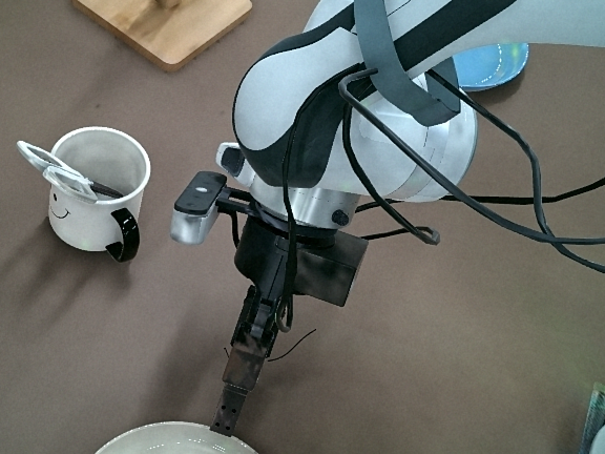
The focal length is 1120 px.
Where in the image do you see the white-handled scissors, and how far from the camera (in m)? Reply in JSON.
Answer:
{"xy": [55, 170], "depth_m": 0.982}

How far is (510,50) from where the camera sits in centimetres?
141.2

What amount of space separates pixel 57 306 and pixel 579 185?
2.035ft

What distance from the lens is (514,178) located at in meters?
1.29

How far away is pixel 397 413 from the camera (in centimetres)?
106.8

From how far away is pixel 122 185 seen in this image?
1.13 meters

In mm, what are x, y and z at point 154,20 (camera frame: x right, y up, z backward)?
(-171, 239, -1297)

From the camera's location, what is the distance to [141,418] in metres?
1.00

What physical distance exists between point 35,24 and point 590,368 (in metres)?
0.71

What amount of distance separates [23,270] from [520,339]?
1.648 feet

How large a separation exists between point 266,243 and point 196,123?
375 millimetres

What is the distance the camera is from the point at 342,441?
1036 millimetres

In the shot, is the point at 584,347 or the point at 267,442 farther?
the point at 584,347

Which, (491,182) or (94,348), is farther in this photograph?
(491,182)

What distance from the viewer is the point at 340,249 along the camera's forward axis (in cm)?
91.2

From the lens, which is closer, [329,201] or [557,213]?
[329,201]

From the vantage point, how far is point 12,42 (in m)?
1.24

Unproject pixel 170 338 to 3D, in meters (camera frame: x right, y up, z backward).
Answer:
(-0.125, -0.106, -1.060)
